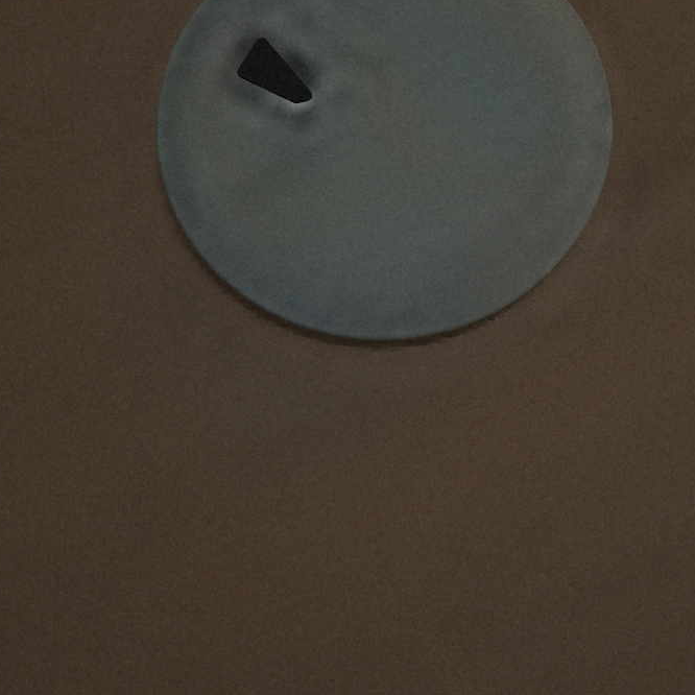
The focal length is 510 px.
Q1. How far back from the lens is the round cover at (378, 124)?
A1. 8.0cm

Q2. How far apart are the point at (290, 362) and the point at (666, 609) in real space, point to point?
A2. 6.7cm

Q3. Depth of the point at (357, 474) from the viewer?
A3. 7.9cm

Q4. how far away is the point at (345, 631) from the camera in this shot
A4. 7.7cm

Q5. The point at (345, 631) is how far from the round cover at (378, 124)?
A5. 7.8cm

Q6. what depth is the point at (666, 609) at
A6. 7.2cm

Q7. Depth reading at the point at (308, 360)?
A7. 8.1cm

